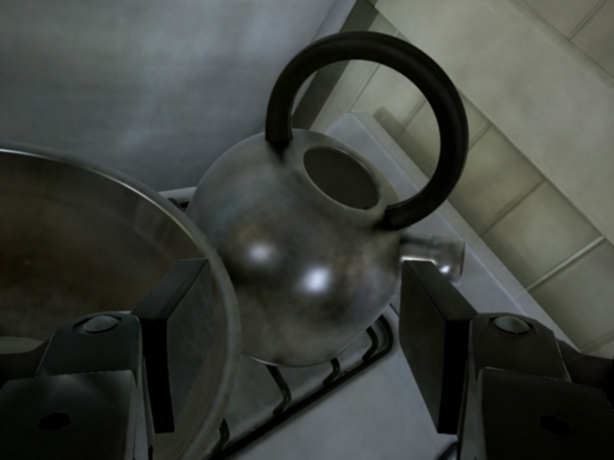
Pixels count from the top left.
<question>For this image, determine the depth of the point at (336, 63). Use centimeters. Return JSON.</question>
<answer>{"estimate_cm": 64.4}</answer>
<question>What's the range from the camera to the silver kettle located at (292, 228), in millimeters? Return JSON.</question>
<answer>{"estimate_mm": 297}</answer>
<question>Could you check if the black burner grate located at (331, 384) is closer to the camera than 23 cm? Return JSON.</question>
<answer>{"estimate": false}</answer>
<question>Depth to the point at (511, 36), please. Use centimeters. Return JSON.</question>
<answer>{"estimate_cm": 46.0}</answer>
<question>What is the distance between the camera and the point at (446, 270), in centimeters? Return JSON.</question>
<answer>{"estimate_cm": 32.6}</answer>
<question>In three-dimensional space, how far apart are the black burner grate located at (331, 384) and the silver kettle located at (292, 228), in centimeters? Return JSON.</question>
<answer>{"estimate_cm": 17.8}</answer>
